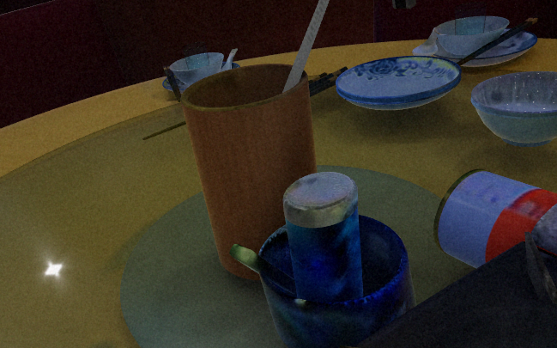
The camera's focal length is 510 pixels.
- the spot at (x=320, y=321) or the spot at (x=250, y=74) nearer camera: The spot at (x=320, y=321).
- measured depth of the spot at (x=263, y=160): 0.374 m.
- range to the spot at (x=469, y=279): 0.306 m.
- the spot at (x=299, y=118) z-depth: 0.381 m.
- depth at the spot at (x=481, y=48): 0.879 m.
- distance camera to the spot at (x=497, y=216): 0.355 m.
